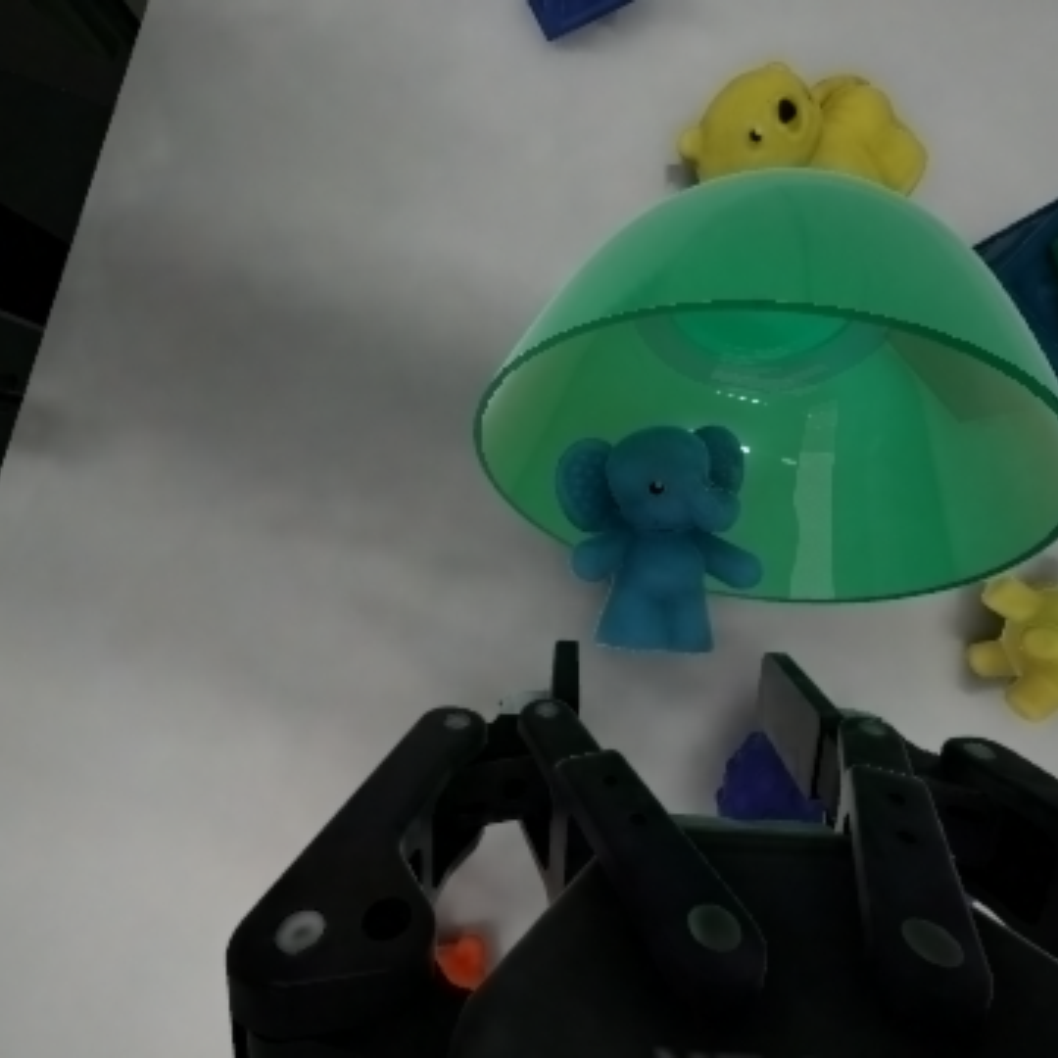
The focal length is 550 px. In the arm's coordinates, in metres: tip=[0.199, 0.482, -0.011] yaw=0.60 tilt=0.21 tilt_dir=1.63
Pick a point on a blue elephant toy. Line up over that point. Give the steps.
Blue elephant toy: pixel (659, 577)
Going straight down, the gripper lands at: (642, 646)
Gap right in the image ≈ 0.006 m
Gap up in the image ≈ 0.024 m
Image right, in the arm's axes = (cos(yaw), sin(yaw)) = (cos(0.60), sin(0.60)) = (0.825, 0.565)
Image up, in the arm's axes = (-sin(yaw), cos(yaw)) = (-0.565, 0.825)
Move = gap right * image right + gap up * image up = 0.006 * (0.825, 0.565) + 0.024 * (-0.565, 0.825) = (-0.009, 0.023) m
Goal = tip + move = (0.199, 0.482) + (-0.009, 0.023) = (0.190, 0.505) m
Length of the move = sqrt((-0.009)^2 + 0.023^2) = 0.025 m
Lined up before the move (within 0.02 m)? 0.025 >= 0.02, so no
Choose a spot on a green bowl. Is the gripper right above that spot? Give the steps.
Green bowl: pixel (938, 448)
Going straight down, the gripper lands at: (642, 646)
Gap right in the image ≈ 0.084 m
Gap up in the image ≈ 0.072 m
Image right, in the arm's axes = (cos(yaw), sin(yaw)) = (cos(0.60), sin(0.60)) = (0.825, 0.565)
Image up, in the arm's axes = (-sin(yaw), cos(yaw)) = (-0.565, 0.825)
Move = gap right * image right + gap up * image up = 0.084 * (0.825, 0.565) + 0.072 * (-0.565, 0.825) = (0.029, 0.107) m
Goal = tip + move = (0.199, 0.482) + (0.029, 0.107) = (0.228, 0.589) m
Length of the move = sqrt(0.029^2 + 0.107^2) = 0.111 m
Lined up (within 0.02 m)? 0.111 >= 0.02, so no
